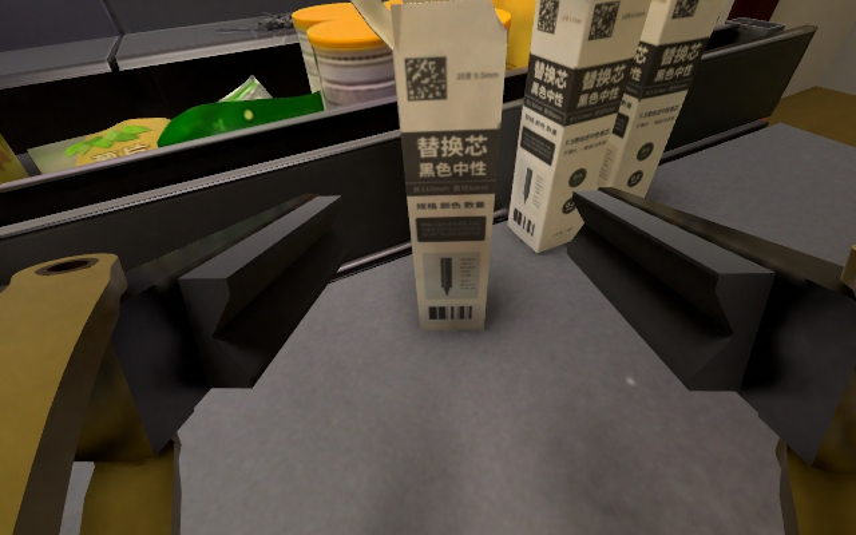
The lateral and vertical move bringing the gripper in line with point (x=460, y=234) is 5 mm to the right and 28 mm down.
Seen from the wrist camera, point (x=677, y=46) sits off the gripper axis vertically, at 77 mm up.
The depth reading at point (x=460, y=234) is 213 mm.
